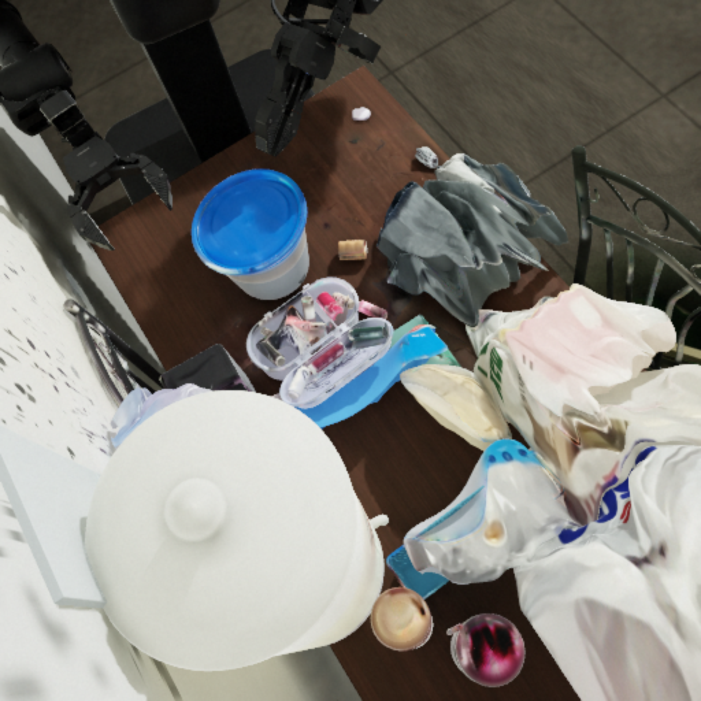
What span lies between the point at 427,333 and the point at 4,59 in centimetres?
83.8

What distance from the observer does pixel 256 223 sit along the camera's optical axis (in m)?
1.122

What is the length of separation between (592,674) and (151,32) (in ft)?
3.900

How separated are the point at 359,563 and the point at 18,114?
945 mm

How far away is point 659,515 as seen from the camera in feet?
2.521

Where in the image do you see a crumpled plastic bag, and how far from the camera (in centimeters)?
(488, 530), 92.4 centimeters

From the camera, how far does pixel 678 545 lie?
2.446 ft

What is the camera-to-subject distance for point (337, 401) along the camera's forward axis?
108.3cm

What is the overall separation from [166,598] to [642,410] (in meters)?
0.673

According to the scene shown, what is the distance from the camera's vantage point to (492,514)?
929mm

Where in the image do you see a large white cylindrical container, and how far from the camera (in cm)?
(217, 507), 51.3 cm

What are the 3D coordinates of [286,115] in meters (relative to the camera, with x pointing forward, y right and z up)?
(1.099, -0.098, 0.362)

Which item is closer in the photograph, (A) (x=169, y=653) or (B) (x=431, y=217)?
(A) (x=169, y=653)

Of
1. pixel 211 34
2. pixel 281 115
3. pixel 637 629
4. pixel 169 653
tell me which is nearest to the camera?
pixel 169 653

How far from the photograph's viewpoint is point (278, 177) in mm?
1144

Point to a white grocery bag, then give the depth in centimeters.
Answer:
(563,375), 96.1 centimeters

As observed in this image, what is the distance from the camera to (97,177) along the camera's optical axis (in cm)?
114.0

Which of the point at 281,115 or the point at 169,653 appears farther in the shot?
the point at 281,115

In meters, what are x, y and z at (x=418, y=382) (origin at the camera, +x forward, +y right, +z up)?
(1.052, 0.100, -0.048)

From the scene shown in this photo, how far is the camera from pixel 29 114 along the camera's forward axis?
46.05 inches
